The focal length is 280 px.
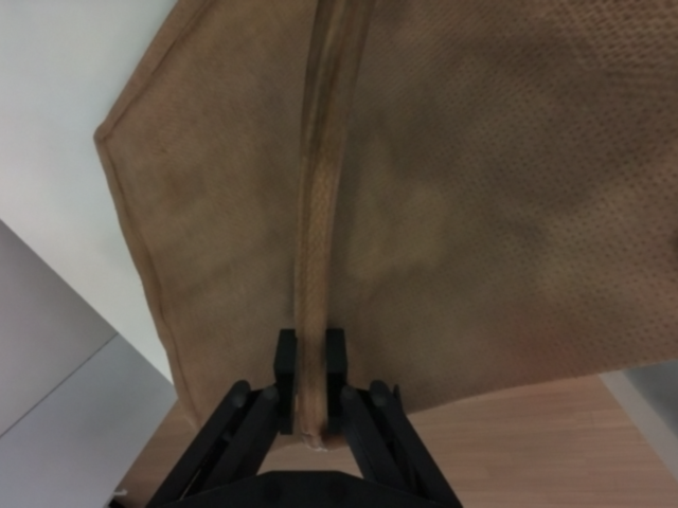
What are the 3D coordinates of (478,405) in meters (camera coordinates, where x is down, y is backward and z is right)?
(0.773, -1.445, 0.698)

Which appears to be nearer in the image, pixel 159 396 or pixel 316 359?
pixel 316 359

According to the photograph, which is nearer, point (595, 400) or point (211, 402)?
point (211, 402)

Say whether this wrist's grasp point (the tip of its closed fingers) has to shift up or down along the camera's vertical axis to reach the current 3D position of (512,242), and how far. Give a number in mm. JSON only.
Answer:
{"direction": "up", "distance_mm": 42}

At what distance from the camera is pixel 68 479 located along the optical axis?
0.405 metres

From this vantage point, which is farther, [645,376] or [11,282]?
[645,376]

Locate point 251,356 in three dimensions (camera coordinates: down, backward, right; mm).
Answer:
(59, -156, -51)

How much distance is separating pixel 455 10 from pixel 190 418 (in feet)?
0.845

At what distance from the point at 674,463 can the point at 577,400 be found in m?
1.137

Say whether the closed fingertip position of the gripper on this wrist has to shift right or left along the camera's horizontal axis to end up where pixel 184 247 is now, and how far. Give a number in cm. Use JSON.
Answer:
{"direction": "left", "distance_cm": 9.2}

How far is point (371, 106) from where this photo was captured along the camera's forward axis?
13.4 centimetres

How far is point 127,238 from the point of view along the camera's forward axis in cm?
19.1

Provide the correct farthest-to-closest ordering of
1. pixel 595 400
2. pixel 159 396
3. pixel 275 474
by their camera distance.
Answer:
pixel 595 400 > pixel 159 396 > pixel 275 474

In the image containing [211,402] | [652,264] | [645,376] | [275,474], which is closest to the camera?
[275,474]

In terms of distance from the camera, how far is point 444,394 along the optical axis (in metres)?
0.120

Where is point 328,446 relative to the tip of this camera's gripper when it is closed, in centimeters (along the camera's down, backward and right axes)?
(4.5, -0.3, 0.7)

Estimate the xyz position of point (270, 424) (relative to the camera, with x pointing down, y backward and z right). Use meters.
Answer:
(0.055, -0.087, -0.022)

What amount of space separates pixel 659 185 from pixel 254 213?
15.9 centimetres

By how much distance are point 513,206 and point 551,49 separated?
0.055 meters

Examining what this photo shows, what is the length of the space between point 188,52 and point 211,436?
20.0cm

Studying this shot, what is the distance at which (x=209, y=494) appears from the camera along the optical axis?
6.5cm

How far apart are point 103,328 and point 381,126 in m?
0.501

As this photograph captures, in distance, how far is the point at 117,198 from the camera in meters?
0.194

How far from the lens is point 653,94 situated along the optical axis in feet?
0.298

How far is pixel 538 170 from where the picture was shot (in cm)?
10.4

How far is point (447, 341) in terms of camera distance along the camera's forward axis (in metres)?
0.120

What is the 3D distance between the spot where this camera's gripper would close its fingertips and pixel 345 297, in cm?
3.1
